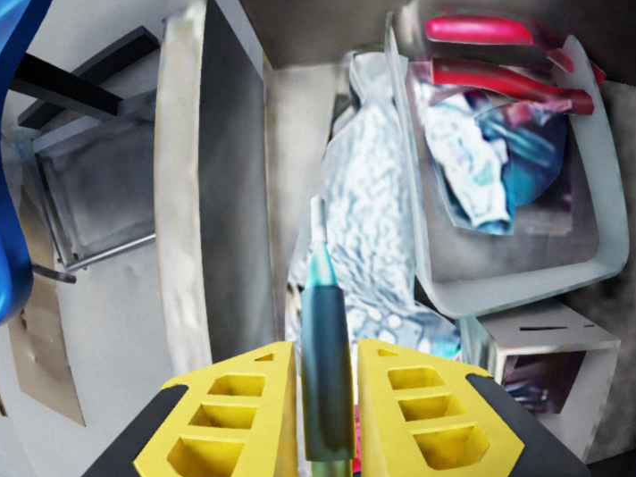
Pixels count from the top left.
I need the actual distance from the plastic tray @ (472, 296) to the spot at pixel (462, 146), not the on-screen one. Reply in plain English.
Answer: The plastic tray @ (472, 296) and the spot at pixel (462, 146) are 0.090 metres apart.
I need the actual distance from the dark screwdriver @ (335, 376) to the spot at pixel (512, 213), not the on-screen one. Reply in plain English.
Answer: The dark screwdriver @ (335, 376) and the spot at pixel (512, 213) are 0.158 metres apart.
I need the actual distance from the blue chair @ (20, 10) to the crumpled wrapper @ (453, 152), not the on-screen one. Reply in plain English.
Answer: The blue chair @ (20, 10) and the crumpled wrapper @ (453, 152) are 0.332 metres apart.
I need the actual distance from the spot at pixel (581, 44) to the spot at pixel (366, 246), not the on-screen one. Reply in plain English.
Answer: The spot at pixel (581, 44) and the spot at pixel (366, 246) are 0.197 metres apart.
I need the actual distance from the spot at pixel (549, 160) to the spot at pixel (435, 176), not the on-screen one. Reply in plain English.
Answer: The spot at pixel (549, 160) and the spot at pixel (435, 176) are 0.081 metres apart.
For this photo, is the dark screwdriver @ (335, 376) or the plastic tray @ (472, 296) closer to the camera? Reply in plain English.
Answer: For the dark screwdriver @ (335, 376) versus the plastic tray @ (472, 296), closer to the camera is the dark screwdriver.
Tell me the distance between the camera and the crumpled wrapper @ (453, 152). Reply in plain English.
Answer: From the lens, the crumpled wrapper @ (453, 152) is about 0.194 metres away.
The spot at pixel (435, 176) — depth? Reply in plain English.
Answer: In camera coordinates, the spot at pixel (435, 176) has a depth of 0.215 metres.
